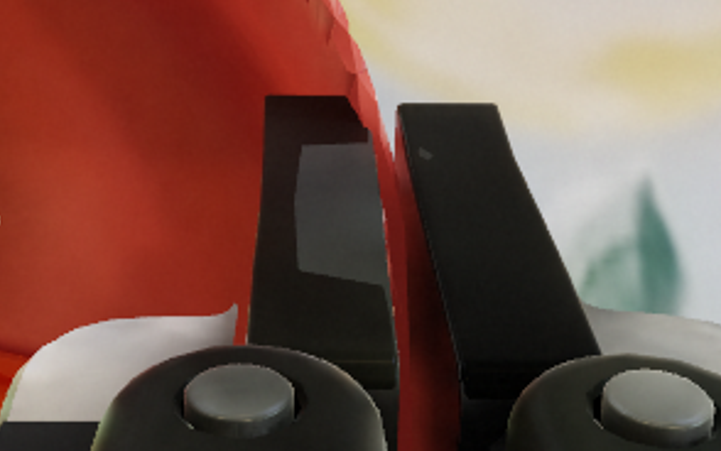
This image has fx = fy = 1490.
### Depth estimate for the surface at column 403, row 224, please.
9.4 cm

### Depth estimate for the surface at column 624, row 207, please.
19.9 cm

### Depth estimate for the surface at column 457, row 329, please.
7.4 cm

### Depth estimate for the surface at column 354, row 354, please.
7.0 cm

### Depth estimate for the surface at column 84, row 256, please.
14.6 cm

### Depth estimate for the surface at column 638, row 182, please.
20.0 cm

